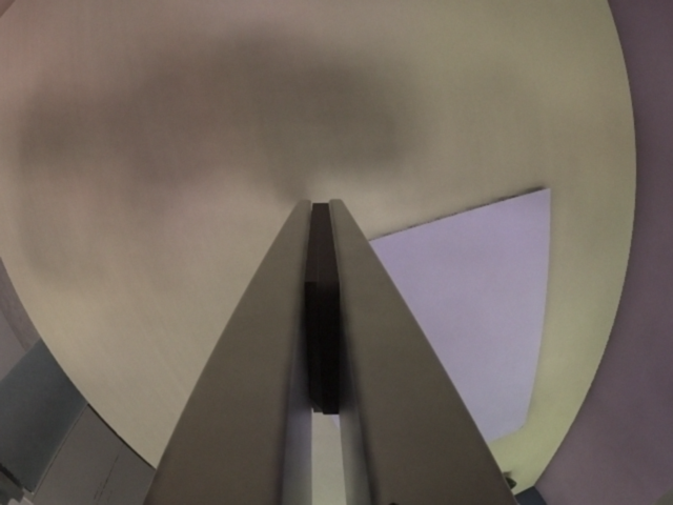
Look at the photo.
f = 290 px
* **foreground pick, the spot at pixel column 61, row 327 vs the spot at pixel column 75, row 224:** The spot at pixel column 75, row 224.
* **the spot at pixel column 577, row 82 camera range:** 5.1 inches.
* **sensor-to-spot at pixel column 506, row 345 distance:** 7.9 inches.
